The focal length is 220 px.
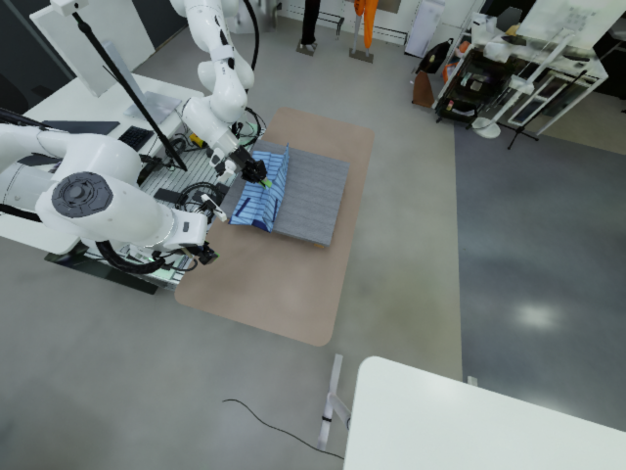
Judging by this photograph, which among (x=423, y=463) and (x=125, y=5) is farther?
(x=125, y=5)

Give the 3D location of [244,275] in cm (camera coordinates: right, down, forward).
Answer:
(-26.9, 15.8, 84.7)

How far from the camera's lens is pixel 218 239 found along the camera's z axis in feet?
2.967

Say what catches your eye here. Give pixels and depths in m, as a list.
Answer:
- board [313, 223]: 0.871 m

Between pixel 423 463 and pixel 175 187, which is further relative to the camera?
pixel 175 187

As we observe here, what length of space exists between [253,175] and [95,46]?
22.35 inches

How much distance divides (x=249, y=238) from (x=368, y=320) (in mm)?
1208

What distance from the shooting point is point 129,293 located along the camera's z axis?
5.304ft

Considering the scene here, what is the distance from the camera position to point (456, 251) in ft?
6.582

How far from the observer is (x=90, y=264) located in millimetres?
1221

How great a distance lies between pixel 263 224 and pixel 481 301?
6.442 ft

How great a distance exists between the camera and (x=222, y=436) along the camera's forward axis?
51.52 inches

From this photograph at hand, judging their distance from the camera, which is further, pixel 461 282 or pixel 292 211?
pixel 461 282

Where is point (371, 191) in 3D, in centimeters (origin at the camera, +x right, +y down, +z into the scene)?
(59.8, -44.7, 223.3)

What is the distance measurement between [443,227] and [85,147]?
2402 millimetres

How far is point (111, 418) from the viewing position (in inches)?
51.28

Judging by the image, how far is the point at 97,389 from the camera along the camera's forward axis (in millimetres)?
1357

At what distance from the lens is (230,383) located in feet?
4.680
